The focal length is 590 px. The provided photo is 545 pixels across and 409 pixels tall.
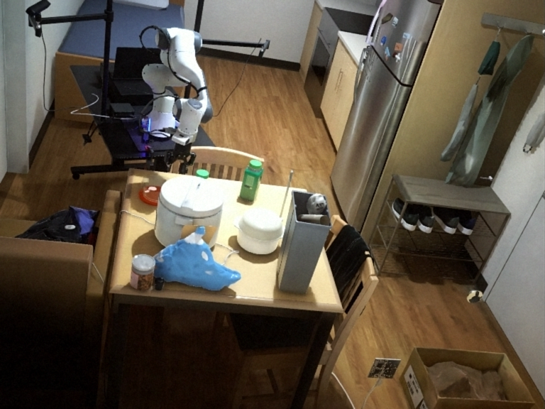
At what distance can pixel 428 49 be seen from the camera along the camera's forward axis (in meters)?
3.44

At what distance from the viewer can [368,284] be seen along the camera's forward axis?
2.45m

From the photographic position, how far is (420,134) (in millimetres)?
3757

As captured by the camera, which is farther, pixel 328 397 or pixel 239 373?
pixel 328 397

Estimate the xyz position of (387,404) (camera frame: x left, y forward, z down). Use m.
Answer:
(-0.591, 3.047, 1.023)

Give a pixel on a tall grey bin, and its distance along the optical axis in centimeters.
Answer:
[292,273], 235.0 centimeters

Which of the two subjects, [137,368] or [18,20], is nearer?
[137,368]

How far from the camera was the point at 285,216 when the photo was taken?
2872 millimetres

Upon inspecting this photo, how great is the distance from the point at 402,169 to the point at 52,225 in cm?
221.7

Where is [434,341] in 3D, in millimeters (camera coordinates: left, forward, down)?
(-961, 3526, 810)

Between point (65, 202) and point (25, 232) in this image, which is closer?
point (25, 232)

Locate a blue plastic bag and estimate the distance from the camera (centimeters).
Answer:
(184, 262), 225.9 centimeters

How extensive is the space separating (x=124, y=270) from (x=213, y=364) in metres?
0.95

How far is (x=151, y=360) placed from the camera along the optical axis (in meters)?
2.96

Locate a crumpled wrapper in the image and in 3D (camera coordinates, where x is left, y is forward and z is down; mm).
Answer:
[318,202], at (-182, 2323, -7)

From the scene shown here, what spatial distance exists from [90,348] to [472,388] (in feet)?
6.09

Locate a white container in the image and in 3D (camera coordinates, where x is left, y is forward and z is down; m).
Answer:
(250, 246), at (0.096, 2.555, 0.181)

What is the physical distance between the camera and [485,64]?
3412 millimetres

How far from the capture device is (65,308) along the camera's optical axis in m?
2.33

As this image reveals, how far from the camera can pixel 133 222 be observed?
8.447ft

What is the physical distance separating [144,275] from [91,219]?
0.73 metres
